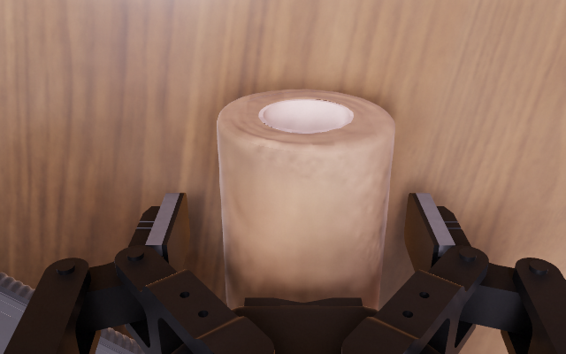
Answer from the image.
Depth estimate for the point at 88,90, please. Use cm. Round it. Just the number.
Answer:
21
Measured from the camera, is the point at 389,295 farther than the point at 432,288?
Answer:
Yes.
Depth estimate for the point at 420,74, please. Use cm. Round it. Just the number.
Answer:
21
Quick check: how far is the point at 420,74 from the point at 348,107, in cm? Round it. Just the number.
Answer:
4
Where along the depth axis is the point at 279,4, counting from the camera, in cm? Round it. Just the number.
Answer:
20
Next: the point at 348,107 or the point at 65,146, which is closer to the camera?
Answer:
point at 348,107
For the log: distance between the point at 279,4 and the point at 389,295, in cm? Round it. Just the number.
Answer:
14
